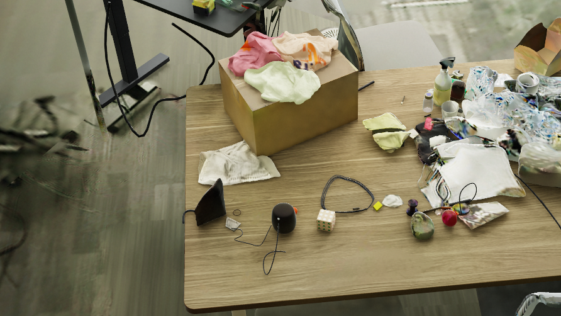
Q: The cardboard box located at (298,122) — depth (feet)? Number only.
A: 11.4
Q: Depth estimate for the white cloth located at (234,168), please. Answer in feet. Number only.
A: 11.3
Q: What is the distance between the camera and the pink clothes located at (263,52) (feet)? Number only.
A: 11.4
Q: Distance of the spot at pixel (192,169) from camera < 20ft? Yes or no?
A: yes
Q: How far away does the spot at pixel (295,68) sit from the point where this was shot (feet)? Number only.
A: 11.3
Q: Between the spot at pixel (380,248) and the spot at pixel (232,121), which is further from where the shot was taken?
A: spot at pixel (232,121)
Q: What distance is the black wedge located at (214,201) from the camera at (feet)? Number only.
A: 10.5
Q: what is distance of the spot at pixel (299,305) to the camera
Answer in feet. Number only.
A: 10.8
